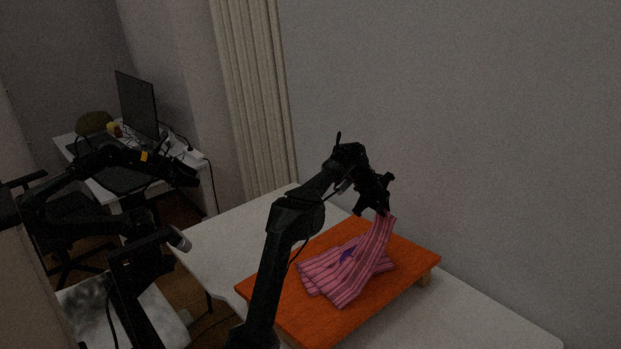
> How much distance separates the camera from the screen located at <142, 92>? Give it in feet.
Around 8.8 ft
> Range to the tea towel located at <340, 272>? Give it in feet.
Around 4.5 ft
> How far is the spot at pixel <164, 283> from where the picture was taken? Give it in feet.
Around 9.1 ft
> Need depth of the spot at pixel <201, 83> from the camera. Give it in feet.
Around 9.0 ft
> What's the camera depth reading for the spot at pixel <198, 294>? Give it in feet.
Around 8.7 ft
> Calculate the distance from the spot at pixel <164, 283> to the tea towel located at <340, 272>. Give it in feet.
Around 5.6 ft
